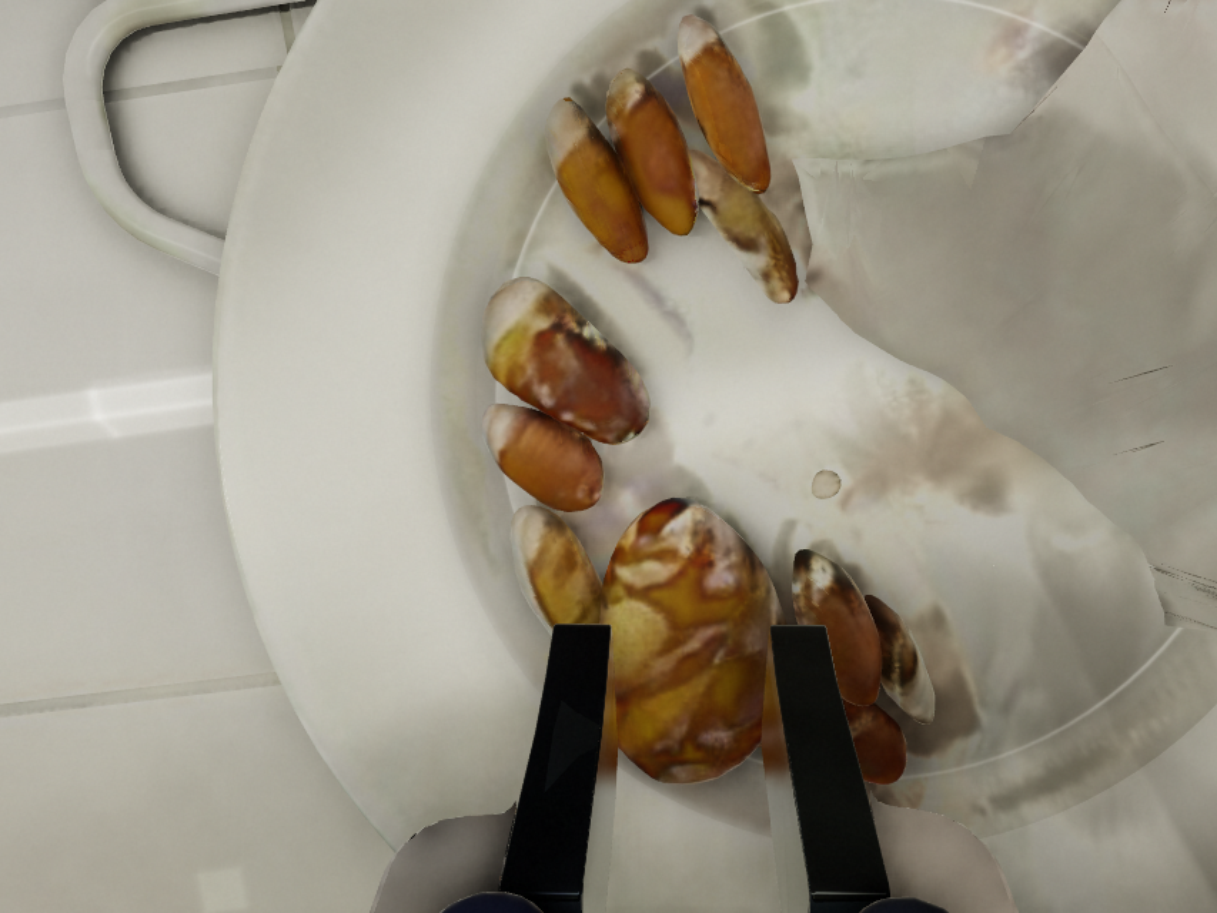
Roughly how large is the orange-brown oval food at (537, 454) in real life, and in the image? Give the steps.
Actual size ≈ 2.3 cm
Edge pixels: (482, 424), (603, 490)
Size in the image = sqrt((603 - 482)^2 + (490 - 424)^2) = 138 px
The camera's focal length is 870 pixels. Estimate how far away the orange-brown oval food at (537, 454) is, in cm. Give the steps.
Depth = focal length * actual size / size in the image = 870 * 2.3 / 138 = 14.5 cm
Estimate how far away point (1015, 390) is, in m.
0.144
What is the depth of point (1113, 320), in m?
0.134
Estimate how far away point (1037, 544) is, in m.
0.150
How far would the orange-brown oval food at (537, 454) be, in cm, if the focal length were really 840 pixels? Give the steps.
Depth = focal length * actual size / size in the image = 840 * 2.3 / 138 = 14.0 cm
